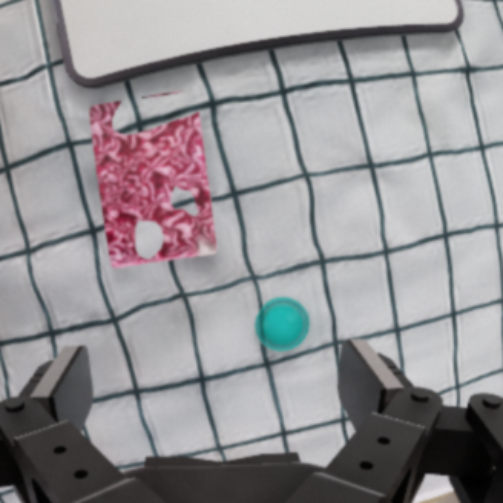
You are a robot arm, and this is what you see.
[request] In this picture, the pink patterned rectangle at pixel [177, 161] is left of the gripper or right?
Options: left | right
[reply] left
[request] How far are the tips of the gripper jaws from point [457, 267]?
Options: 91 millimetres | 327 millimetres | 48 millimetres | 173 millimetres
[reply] 173 millimetres
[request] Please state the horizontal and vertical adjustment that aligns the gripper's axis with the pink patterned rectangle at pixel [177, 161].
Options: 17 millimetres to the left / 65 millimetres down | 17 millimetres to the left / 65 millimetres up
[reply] 17 millimetres to the left / 65 millimetres up
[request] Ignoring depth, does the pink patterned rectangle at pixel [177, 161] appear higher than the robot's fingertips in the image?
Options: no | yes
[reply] yes
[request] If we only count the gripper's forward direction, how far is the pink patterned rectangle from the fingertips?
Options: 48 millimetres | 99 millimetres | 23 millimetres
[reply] 99 millimetres
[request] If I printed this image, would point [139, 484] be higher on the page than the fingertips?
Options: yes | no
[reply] no
